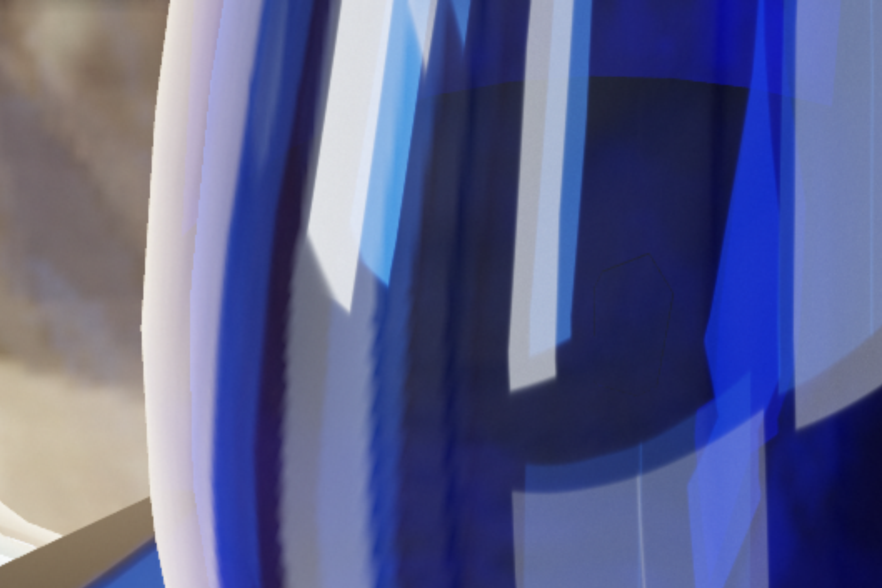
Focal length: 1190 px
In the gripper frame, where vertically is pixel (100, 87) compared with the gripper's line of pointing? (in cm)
up: 4.0 cm
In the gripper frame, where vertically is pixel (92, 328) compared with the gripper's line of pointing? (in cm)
up: 1.5 cm
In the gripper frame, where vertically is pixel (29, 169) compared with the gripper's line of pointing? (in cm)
up: 3.2 cm
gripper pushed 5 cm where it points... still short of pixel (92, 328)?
nope
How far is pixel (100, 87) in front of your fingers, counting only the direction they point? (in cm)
roughly 0.9 cm
